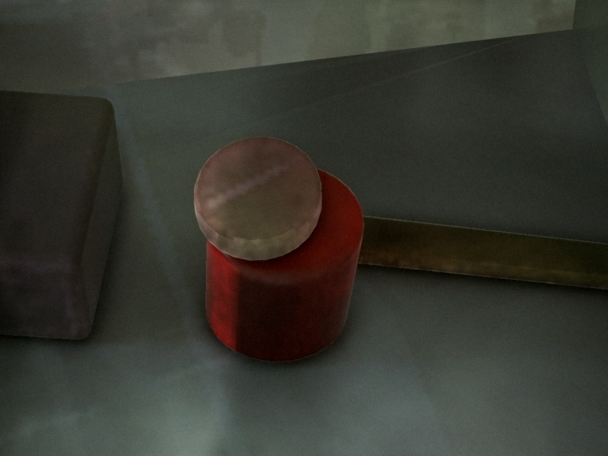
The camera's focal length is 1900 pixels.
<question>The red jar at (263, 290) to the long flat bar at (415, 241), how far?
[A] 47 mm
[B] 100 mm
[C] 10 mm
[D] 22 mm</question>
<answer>B</answer>
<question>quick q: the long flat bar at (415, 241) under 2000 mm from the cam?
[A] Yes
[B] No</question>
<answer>A</answer>
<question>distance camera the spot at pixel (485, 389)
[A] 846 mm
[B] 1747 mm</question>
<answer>A</answer>
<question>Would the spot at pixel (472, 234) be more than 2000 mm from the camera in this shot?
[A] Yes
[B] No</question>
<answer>B</answer>
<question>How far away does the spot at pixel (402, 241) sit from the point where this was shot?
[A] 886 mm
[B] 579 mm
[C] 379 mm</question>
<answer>A</answer>
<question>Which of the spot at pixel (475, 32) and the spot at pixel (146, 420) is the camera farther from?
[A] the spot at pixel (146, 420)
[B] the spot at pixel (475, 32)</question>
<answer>B</answer>
